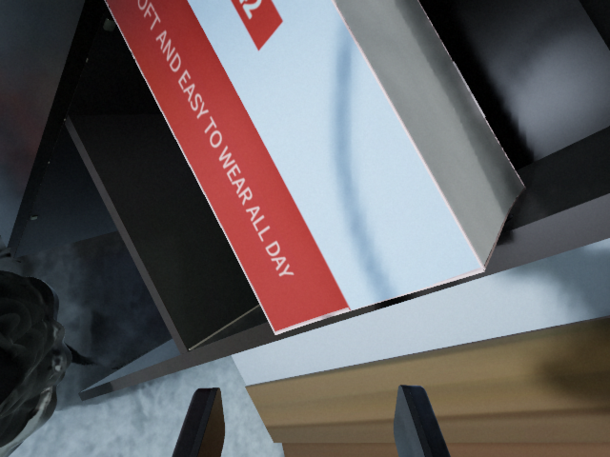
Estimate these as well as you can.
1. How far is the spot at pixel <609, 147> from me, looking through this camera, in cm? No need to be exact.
24
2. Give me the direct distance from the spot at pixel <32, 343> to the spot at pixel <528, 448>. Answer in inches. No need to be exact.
31
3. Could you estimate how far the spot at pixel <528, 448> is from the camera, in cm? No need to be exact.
53
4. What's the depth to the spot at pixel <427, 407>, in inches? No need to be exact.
4
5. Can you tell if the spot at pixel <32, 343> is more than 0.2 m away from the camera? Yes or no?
yes
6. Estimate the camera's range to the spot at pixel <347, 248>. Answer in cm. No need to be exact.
14
